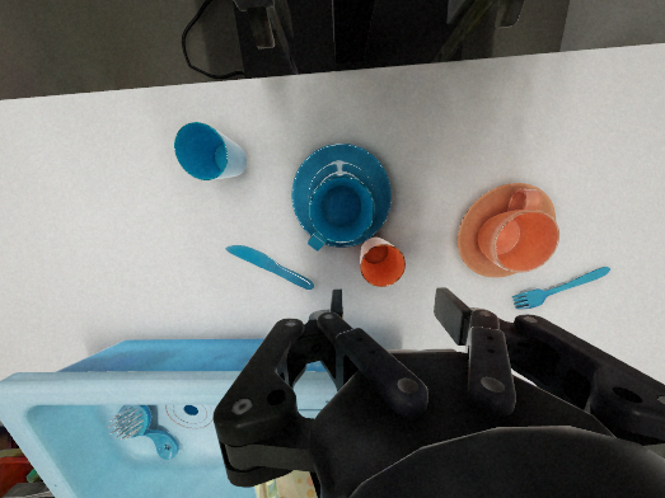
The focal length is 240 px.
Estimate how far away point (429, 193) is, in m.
0.243
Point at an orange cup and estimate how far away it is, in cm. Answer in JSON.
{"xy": [380, 264], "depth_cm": 26.1}
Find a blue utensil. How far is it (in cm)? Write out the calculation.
Location: (136, 421)
Opposite edges: (115, 415), (177, 442)
Size in pixels = sqrt((177 - 115)^2 + (442 - 415)^2) = 68 px
Real size: about 8.1 cm
Distance from the camera = focal length * real size / size in pixels = 240 * 8.1 / 68 = 28.6 cm
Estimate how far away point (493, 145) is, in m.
0.228
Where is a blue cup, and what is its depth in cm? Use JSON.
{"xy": [341, 200], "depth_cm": 23.9}
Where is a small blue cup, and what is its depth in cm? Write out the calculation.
Location: (197, 146)
Opposite edges: (193, 177), (222, 134)
Size in pixels = sqrt((222 - 193)^2 + (177 - 134)^2) = 52 px
Real size: about 4.2 cm
Distance from the camera = focal length * real size / size in pixels = 240 * 4.2 / 52 = 19.4 cm
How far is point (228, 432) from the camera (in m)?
0.066
